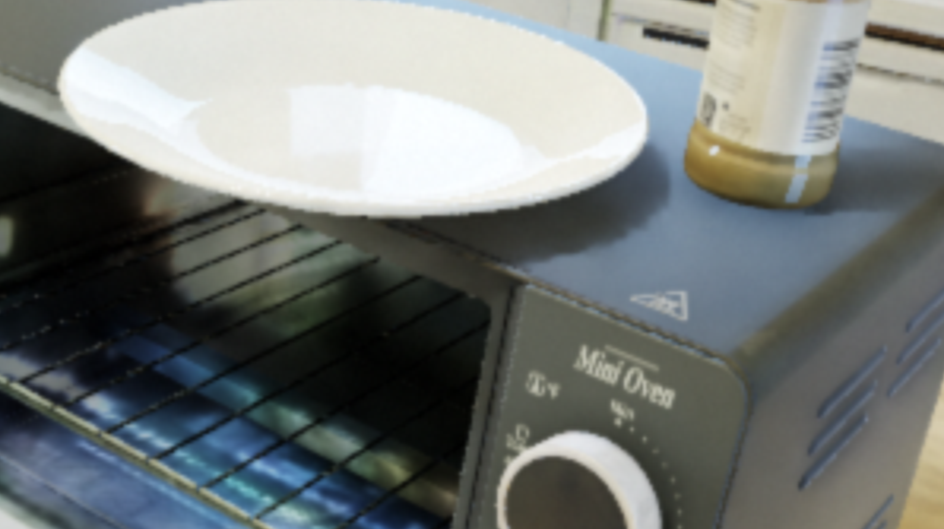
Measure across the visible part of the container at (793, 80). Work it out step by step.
Real span ≈ 4.2 cm
Edges: (709, 48), (853, 75)
Span in pixels = sqrt((853 - 709)^2 + (75 - 48)^2) = 147 px
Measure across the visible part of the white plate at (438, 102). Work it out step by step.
Real span ≈ 17.0 cm
Edges: (63, 106), (643, 106)
Span in pixels = 643 - 63 = 580 px
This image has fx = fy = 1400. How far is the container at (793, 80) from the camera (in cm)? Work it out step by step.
Depth = focal length * real span / span in pixels = 1400 * 4.2 / 147 = 40.0 cm
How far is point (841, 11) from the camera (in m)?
0.393
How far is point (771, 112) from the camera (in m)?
0.406
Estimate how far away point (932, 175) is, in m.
0.465
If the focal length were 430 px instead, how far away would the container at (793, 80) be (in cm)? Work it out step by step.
Depth = focal length * real span / span in pixels = 430 * 4.2 / 147 = 12.3 cm
